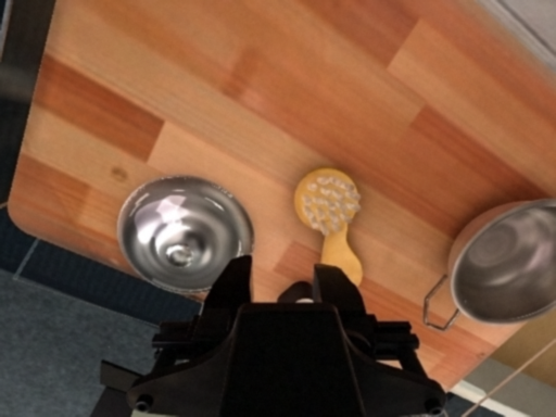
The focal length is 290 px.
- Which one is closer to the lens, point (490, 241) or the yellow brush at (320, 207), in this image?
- the yellow brush at (320, 207)
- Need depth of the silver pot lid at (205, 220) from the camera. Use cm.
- 18.0 centimetres
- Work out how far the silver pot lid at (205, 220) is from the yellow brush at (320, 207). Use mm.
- 72 millimetres
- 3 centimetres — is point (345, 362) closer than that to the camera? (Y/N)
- N
